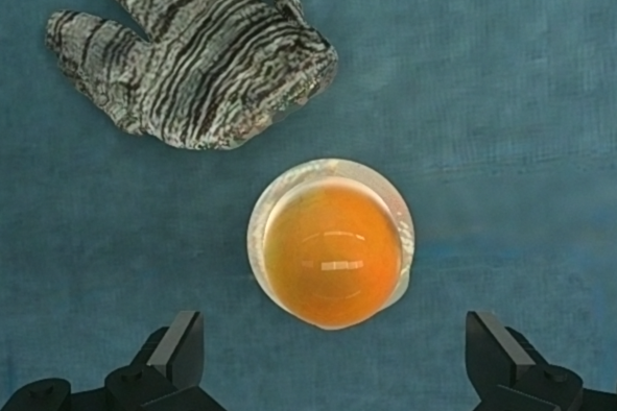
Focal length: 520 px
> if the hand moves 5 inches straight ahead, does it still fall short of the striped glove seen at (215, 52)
No.
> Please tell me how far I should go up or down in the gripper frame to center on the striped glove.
4.0 inches up.
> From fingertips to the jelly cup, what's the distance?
2.3 inches.
